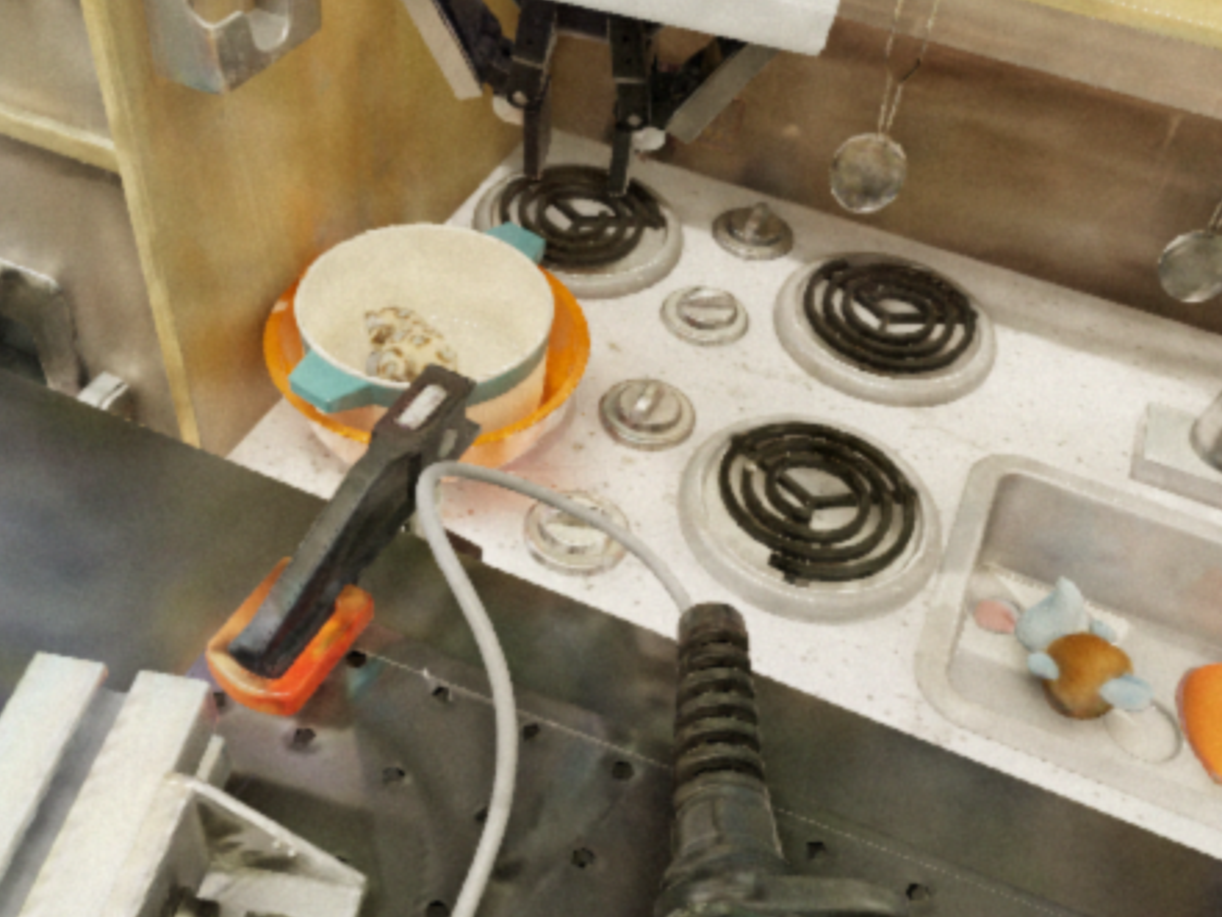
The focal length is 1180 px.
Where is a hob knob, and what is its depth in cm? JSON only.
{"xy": [694, 303], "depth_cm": 69.9}
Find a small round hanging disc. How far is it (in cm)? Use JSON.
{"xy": [1184, 261], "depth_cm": 66.3}
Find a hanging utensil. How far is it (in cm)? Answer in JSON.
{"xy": [860, 187], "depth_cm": 70.8}
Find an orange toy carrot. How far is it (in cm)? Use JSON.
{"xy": [1220, 743], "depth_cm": 59.9}
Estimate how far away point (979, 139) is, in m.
0.730
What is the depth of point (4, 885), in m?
0.234
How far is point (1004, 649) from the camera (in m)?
0.642
